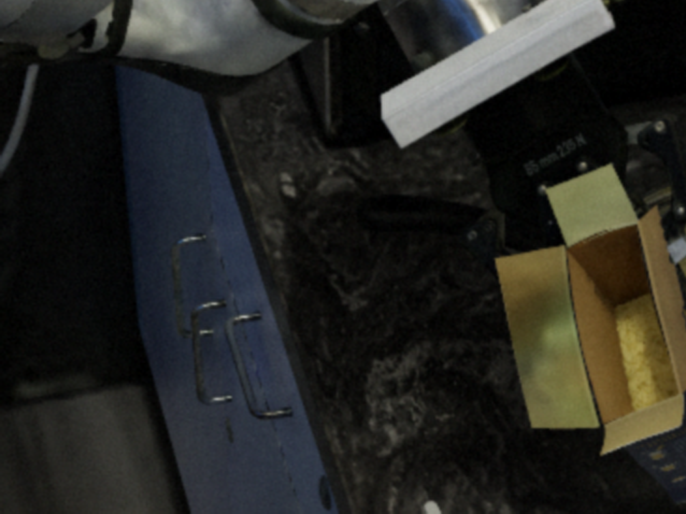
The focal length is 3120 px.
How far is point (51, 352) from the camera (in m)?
3.188
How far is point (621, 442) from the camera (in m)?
1.614
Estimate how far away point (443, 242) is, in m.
2.103
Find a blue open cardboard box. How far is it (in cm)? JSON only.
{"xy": [651, 399], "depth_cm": 172.8}
